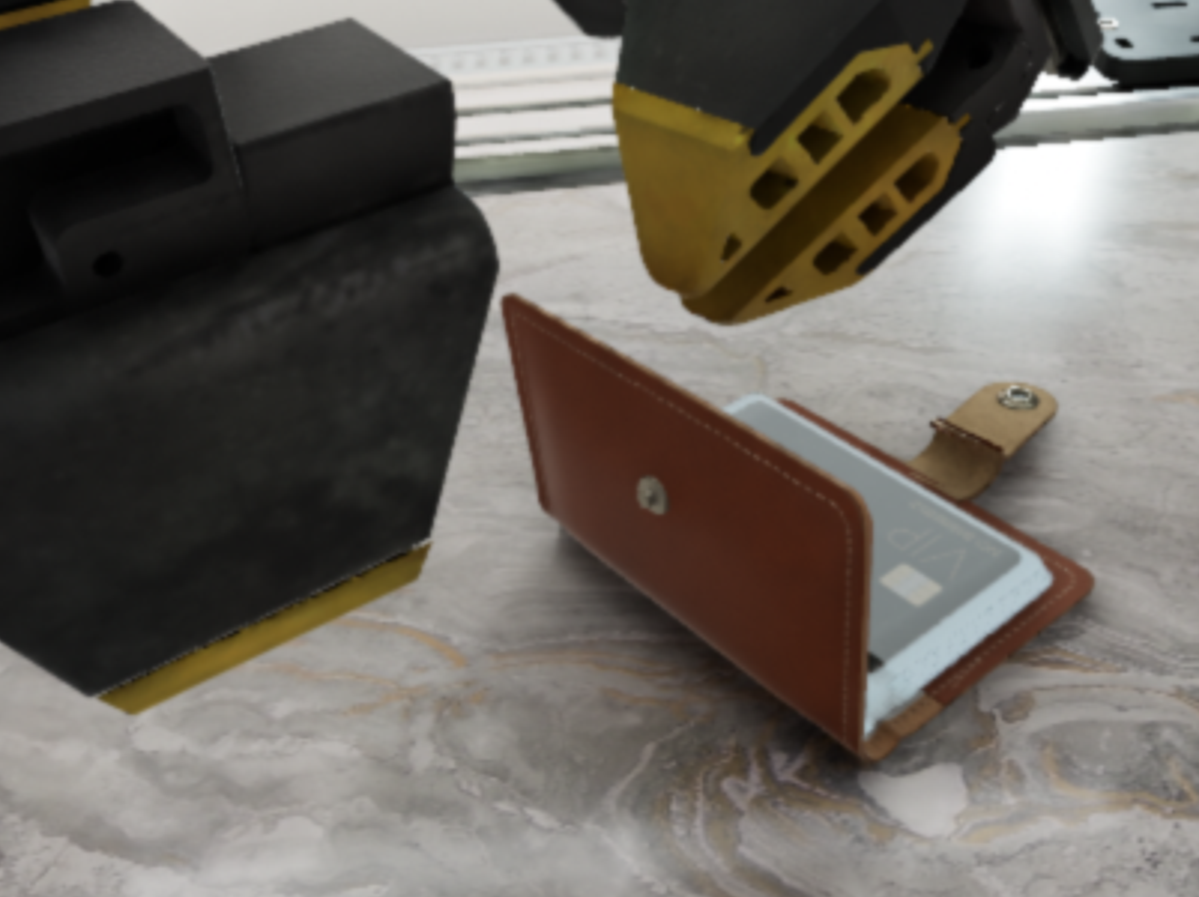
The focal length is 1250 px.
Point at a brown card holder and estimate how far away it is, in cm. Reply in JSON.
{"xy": [674, 476], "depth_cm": 24.7}
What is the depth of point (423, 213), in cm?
11.1
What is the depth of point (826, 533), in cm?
21.8
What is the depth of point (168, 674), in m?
0.119
